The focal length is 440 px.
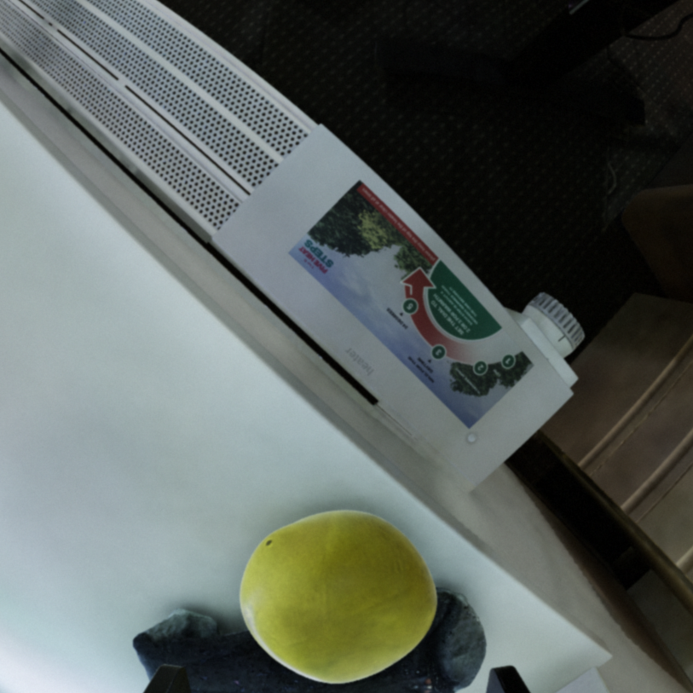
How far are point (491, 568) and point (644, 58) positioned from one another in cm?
127.3

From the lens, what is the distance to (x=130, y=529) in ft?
0.601

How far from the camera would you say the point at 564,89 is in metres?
0.771

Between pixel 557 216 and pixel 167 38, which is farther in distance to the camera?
pixel 557 216

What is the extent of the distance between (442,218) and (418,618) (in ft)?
2.812

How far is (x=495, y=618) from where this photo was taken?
200 mm

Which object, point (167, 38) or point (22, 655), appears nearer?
point (22, 655)

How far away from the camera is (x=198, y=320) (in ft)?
0.533

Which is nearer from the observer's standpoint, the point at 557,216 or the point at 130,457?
the point at 130,457

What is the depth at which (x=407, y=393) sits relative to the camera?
0.346 m

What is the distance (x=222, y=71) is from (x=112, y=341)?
0.803ft

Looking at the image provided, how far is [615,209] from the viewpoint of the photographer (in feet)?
2.916

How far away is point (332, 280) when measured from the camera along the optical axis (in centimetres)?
32.5

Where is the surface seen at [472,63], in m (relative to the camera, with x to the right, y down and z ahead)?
(0.258, -0.582, 0.759)

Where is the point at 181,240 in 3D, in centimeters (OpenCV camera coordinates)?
(-12.4, -8.0, 31.3)

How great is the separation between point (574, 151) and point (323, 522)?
3.364 ft

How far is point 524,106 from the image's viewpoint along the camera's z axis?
0.839 meters
